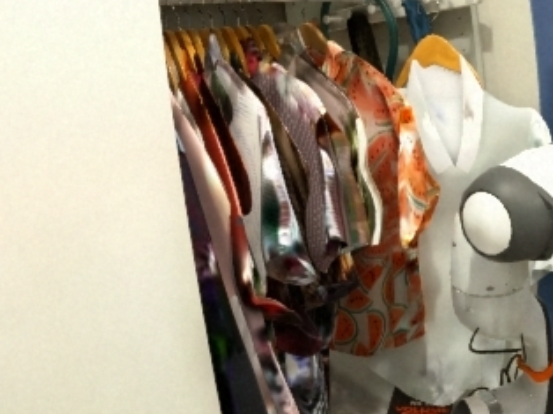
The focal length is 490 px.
(1) At what distance from the camera does the point at (217, 207) appear in mm? Reply in plain English.
Solution: About 658 millimetres from the camera.
(2) checking depth order, the point at (335, 201) or the point at (169, 210) nearer the camera? Reply in plain English.
Solution: The point at (169, 210) is nearer.
(3) delta depth the point at (309, 6) vs the point at (4, 210) in mm? Reply in plain English.
Solution: The point at (309, 6) sits 849 millimetres further back.
(4) Could you tell me how far apart the point at (298, 6) and the point at (4, 210) really are in mm? Reply in plain English.
Solution: 1073 millimetres or so.
(5) Measure the straight-line distance from the point at (169, 210) to the point at (0, 147). (Unit: mm) Reply in plain English.
Solution: Straight line: 162 millimetres.
(6) How much further from the camera does the point at (298, 6) appear to be than the point at (0, 147) in mm? Reply in plain English.
Solution: Around 891 millimetres deeper.
